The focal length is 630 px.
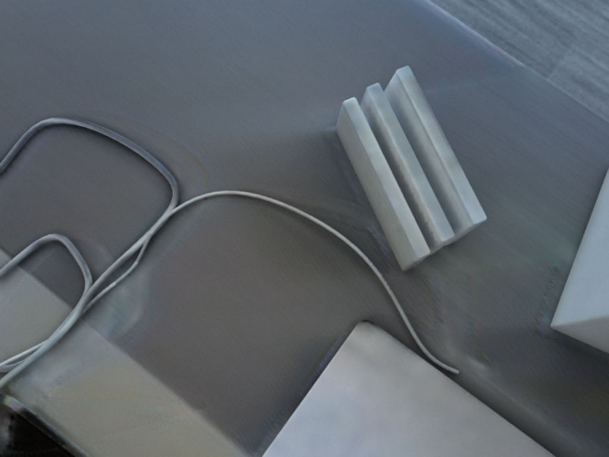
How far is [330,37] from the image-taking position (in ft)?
2.616

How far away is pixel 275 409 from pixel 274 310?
4.28 inches

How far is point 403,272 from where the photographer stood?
2.393ft

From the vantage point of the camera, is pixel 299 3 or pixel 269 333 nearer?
pixel 269 333

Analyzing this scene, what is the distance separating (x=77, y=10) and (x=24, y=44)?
0.080 metres

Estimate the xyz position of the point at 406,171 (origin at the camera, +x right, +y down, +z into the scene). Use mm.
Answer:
(110, -62, 680)

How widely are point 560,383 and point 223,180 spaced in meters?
0.449

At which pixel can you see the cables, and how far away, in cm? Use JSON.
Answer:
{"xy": [86, 298], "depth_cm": 70.2}

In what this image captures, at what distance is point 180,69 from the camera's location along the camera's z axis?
0.789 m

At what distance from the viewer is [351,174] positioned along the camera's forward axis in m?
0.757

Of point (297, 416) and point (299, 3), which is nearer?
point (297, 416)

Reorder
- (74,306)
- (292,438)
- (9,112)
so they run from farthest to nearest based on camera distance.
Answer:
(9,112) > (74,306) > (292,438)

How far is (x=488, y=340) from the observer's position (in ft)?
2.334

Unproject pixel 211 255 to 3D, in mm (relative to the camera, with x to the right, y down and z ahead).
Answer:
(-109, 32, 736)

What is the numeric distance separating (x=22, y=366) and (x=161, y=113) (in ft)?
1.089

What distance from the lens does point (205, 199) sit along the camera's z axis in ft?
2.465

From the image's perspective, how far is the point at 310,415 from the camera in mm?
681

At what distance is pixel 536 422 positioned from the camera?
0.691 meters
